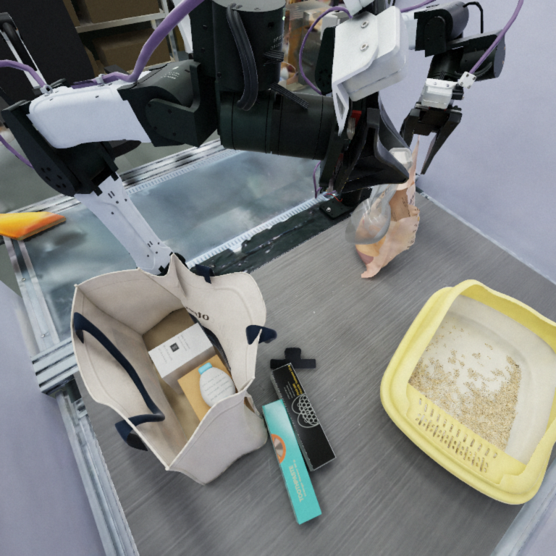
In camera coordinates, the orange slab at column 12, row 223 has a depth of 85 centimetres.
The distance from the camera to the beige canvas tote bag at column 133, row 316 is 61 centimetres.
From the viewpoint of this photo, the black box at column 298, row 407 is 57 centimetres away.
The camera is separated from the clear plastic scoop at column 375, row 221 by 42 centimetres.
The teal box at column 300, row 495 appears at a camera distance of 49 centimetres.
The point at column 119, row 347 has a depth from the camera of 55 centimetres.
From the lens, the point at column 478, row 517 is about 52 centimetres away.
